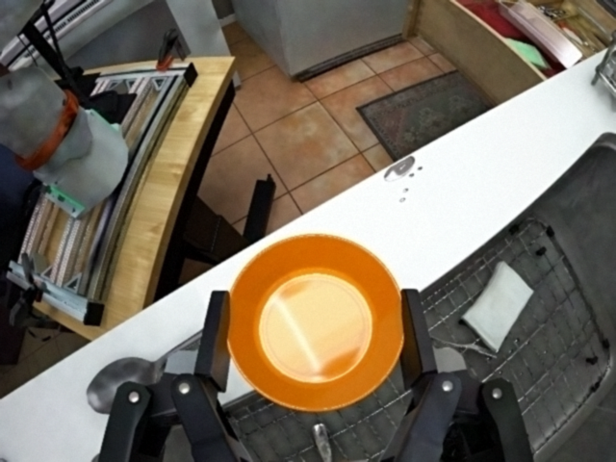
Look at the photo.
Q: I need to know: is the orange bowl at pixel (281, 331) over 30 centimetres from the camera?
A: No
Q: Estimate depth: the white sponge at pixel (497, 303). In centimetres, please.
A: Roughly 36.9 centimetres from the viewpoint.
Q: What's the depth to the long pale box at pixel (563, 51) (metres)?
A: About 0.354 metres.
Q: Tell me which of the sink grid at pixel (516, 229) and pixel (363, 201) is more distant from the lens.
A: I think the sink grid at pixel (516, 229).
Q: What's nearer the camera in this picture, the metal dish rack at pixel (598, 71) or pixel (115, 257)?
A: That's the metal dish rack at pixel (598, 71).
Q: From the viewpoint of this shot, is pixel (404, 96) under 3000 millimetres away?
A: Yes
